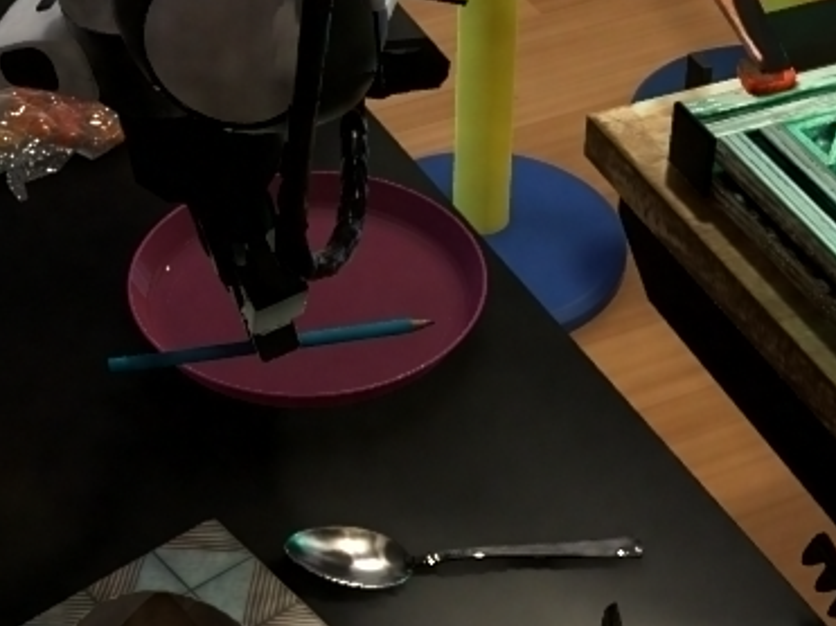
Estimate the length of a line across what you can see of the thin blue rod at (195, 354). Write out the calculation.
True size ≈ 7.6 cm
Opposite edges: (106, 367), (254, 347)
Size in pixels = √((254 - 106)² + (367 - 347)²) = 149 px
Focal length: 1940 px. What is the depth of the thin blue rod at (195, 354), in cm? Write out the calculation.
Depth = focal length × true size / size in pixels = 1940 × 7.6 / 149 = 99.0 cm
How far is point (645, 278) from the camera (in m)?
1.11
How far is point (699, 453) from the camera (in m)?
1.96
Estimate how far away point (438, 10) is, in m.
2.69
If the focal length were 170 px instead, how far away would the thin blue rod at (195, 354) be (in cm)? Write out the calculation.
Depth = focal length × true size / size in pixels = 170 × 7.6 / 149 = 8.7 cm
